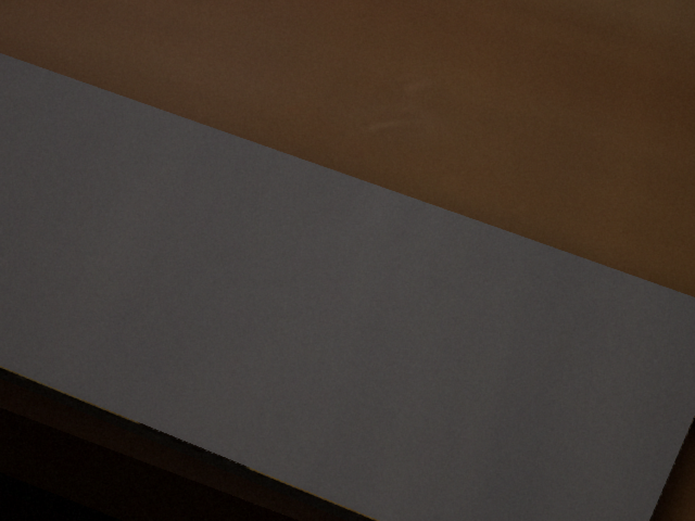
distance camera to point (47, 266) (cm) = 38.7
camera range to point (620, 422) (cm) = 36.4
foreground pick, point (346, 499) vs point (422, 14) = point (346, 499)
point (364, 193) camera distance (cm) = 41.3
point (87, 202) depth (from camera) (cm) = 40.4
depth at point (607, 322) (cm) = 38.6
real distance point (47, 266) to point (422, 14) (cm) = 14.7
